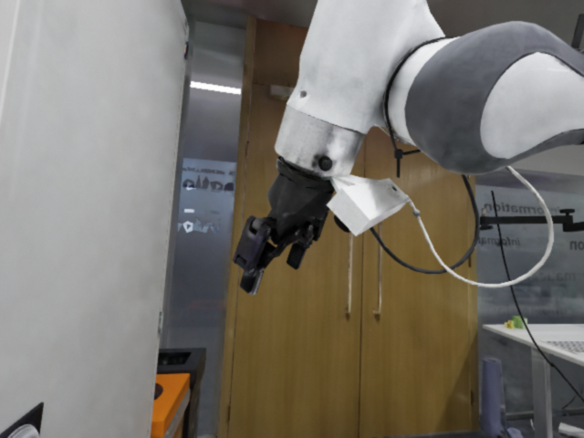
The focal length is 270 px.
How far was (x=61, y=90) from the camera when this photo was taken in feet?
1.193

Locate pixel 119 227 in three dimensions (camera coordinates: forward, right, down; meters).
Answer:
(0.552, -0.332, 0.017)

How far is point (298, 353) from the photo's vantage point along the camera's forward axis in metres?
1.763

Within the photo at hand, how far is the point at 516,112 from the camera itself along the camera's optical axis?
16.3 centimetres

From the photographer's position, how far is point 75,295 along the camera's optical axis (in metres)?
0.422

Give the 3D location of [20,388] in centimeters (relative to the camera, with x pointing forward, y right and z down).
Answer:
(33.1, -30.7, 19.4)

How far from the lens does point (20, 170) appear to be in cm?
31.0

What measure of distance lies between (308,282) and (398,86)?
1.671 m

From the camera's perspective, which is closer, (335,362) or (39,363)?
(39,363)

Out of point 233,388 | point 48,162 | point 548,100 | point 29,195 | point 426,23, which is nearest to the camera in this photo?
point 548,100

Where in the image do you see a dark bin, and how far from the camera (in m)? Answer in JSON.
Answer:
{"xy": [194, 360], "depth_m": 1.340}

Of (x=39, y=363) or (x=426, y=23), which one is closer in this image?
(x=426, y=23)

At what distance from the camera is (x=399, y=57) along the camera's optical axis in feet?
0.789

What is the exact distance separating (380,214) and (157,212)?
0.701 metres

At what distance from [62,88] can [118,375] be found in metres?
0.546

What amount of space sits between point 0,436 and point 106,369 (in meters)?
0.240

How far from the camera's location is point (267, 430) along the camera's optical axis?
1701 mm

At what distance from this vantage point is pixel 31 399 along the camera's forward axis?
0.349 m
